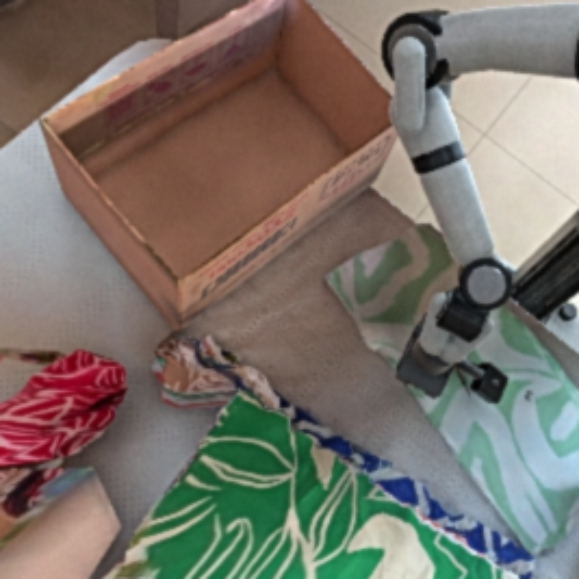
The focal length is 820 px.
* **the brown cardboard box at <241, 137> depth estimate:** 128 centimetres
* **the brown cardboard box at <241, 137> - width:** 44 centimetres
